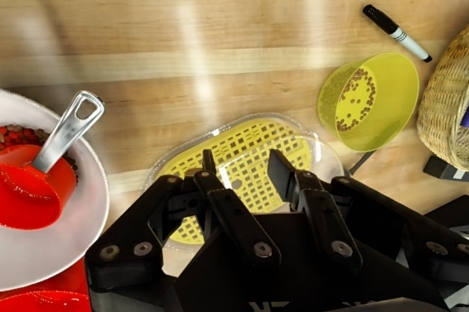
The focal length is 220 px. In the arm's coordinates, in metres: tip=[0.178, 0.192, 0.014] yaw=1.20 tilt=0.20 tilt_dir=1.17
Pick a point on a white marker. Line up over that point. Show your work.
White marker: at (410, 46)
Where the gripper would land: (207, 123)
Gap right in the image: about 0.272 m
Gap up in the image: about 0.099 m
Image right, in the arm's axes = (cos(yaw), sin(yaw)) = (cos(1.20), sin(1.20)) = (0.362, 0.932)
Image up, in the arm's axes = (-sin(yaw), cos(yaw)) = (-0.932, 0.362)
Move = gap right * image right + gap up * image up = 0.272 * (0.362, 0.932) + 0.099 * (-0.932, 0.362) = (0.006, 0.289) m
Goal = tip + move = (0.178, 0.192) + (0.006, 0.289) = (0.184, 0.481) m
Distance to move = sqrt(0.006^2 + 0.289^2) = 0.289 m
Lined up already (within 0.02 m)? 0.289 >= 0.02, so no
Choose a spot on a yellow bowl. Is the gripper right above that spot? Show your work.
Yellow bowl: at (388, 78)
Where the gripper would land: (207, 123)
Gap right in the image: about 0.237 m
Gap up in the image: about 0.059 m
Image right, in the arm's axes = (cos(yaw), sin(yaw)) = (cos(1.20), sin(1.20)) = (0.362, 0.932)
Image up, in the arm's axes = (-sin(yaw), cos(yaw)) = (-0.932, 0.362)
Move = gap right * image right + gap up * image up = 0.237 * (0.362, 0.932) + 0.059 * (-0.932, 0.362) = (0.031, 0.242) m
Goal = tip + move = (0.178, 0.192) + (0.031, 0.242) = (0.209, 0.434) m
Distance to move = sqrt(0.031^2 + 0.242^2) = 0.244 m
Lined up (within 0.02 m)? 0.244 >= 0.02, so no
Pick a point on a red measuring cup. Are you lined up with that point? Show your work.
Red measuring cup: at (33, 199)
Where the gripper would land: (207, 123)
Gap right in the image: about -0.182 m
Gap up in the image: about -0.065 m
Image right, in the arm's axes = (cos(yaw), sin(yaw)) = (cos(1.20), sin(1.20)) = (0.362, 0.932)
Image up, in the arm's axes = (-sin(yaw), cos(yaw)) = (-0.932, 0.362)
Move = gap right * image right + gap up * image up = -0.182 * (0.362, 0.932) + (-0.065) * (-0.932, 0.362) = (-0.005, -0.193) m
Goal = tip + move = (0.178, 0.192) + (-0.005, -0.193) = (0.173, -0.001) m
Distance to move = sqrt((-0.005)^2 + (-0.193)^2) = 0.193 m
Lined up (within 0.02 m)? 0.193 >= 0.02, so no
